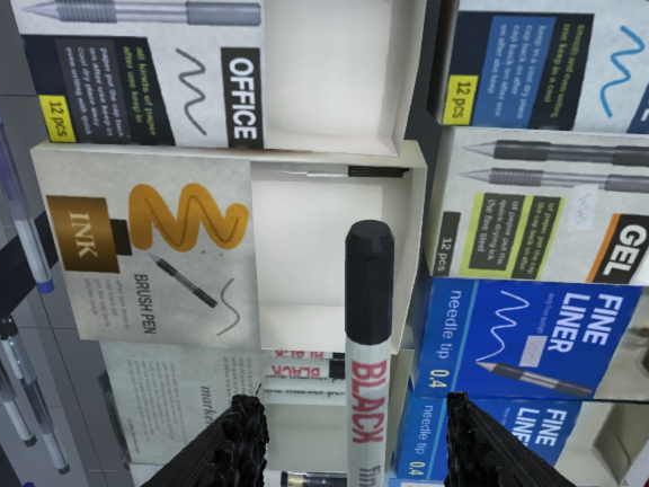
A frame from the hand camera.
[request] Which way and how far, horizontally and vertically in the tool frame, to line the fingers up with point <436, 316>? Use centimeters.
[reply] To center point <436, 316> on the tool axis, the gripper moves 4.4 centimeters right and 5.4 centimeters down.
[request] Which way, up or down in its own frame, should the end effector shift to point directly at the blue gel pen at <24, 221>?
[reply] To aim directly at the blue gel pen at <24, 221>, the end effector must shift, in its own frame, down.
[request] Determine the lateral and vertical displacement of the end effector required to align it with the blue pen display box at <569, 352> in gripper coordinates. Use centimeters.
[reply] Move the gripper 11.3 centimeters right and 7.6 centimeters down.
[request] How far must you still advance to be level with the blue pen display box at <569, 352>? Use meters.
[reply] It's 0.132 meters.
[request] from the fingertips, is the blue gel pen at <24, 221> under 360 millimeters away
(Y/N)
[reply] Y.
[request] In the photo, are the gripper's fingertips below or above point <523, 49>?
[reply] The gripper's fingertips appear below point <523, 49> in the photo.
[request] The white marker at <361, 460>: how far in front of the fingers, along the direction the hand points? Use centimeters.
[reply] About 1.6 centimeters.
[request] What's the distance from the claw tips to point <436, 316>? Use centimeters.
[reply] Around 14.6 centimeters, I'd say.
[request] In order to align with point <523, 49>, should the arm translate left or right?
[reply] Going by the photo, right.
